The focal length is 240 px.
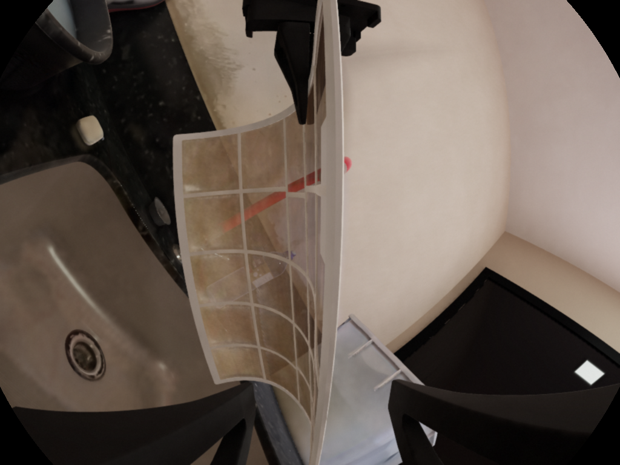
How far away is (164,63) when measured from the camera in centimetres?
33.1

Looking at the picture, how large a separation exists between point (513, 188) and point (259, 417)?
1.735 meters

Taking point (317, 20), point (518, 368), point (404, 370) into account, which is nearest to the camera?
point (317, 20)

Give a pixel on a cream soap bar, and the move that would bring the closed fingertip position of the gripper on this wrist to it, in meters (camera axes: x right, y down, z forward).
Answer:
[92, 129], offset (-0.322, -0.211, 0.149)

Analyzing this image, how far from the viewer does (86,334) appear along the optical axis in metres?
0.266

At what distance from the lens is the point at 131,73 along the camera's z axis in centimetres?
30.7

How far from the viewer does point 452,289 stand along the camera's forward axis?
1187 millimetres

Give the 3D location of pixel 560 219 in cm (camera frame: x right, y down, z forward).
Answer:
(150.3, -7.8, 85.7)

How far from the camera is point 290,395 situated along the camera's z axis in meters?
0.323

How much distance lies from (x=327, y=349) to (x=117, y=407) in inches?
17.85

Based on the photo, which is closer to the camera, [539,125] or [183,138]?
[183,138]

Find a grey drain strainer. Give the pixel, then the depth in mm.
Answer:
[160, 218], 380 mm

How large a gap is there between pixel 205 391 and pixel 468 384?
3.386ft

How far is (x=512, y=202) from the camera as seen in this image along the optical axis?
1183mm

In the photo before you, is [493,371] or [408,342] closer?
[493,371]

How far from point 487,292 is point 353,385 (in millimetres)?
1107

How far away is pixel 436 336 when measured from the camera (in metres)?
1.001

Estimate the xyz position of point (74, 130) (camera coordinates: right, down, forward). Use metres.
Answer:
(-0.314, -0.136, 0.184)

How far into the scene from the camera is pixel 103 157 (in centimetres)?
26.1
